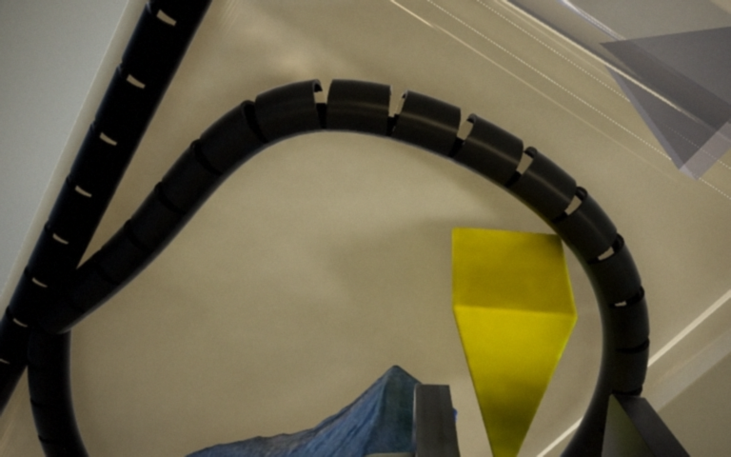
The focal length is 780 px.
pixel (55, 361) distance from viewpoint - 20.0 centimetres
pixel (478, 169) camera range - 15.7 centimetres
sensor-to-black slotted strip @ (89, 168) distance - 16.5 centimetres
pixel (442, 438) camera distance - 13.7 centimetres
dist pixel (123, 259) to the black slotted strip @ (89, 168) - 2.3 centimetres
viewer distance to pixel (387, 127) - 16.1 centimetres
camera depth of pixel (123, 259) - 17.7 centimetres
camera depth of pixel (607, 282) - 16.9 centimetres
